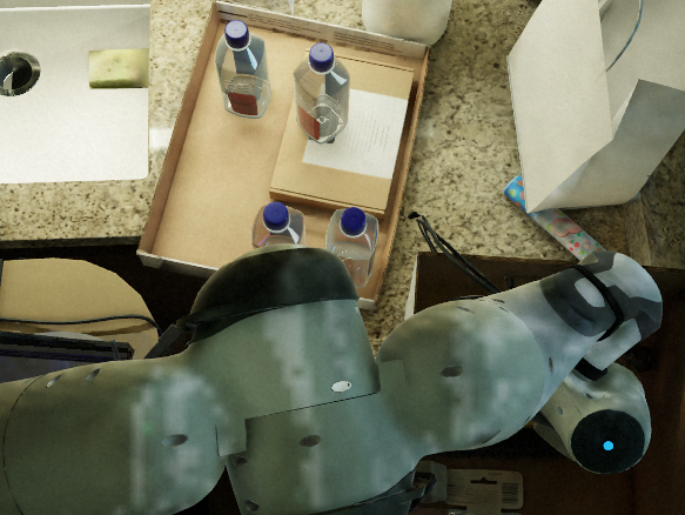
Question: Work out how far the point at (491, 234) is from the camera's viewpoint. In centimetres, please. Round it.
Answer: 123

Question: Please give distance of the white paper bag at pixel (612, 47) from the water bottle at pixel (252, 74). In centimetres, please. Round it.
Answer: 48

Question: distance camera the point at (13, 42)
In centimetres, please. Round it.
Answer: 147

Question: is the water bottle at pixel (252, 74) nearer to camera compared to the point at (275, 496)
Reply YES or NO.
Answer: NO

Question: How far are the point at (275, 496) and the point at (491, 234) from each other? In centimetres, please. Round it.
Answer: 76

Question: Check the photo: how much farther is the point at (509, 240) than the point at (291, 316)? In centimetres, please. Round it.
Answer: 68

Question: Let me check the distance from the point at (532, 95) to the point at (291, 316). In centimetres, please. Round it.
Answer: 70

